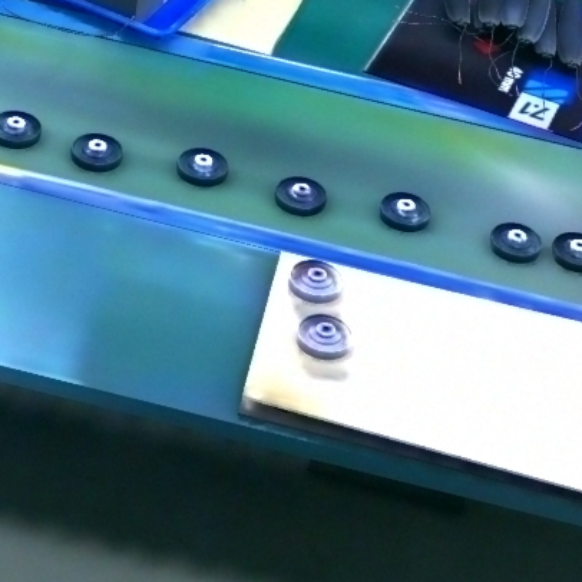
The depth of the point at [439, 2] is 3.42 meters.
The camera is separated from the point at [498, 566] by 3.53 meters.
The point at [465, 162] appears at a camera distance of 3.10 meters.
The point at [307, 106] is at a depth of 3.15 meters.
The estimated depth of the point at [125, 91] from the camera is 3.12 meters.
